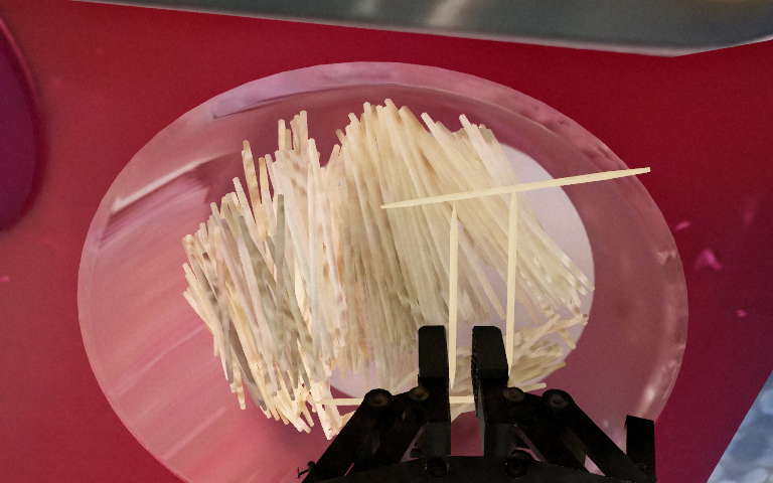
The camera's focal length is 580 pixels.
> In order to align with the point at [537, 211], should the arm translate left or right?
right
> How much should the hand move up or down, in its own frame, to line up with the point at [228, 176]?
51 mm up
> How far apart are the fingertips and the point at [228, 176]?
82 mm
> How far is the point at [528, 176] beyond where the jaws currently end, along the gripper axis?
8 mm
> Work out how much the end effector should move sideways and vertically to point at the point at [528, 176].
15 mm right; 52 mm up
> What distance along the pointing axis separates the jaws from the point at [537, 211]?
8 mm
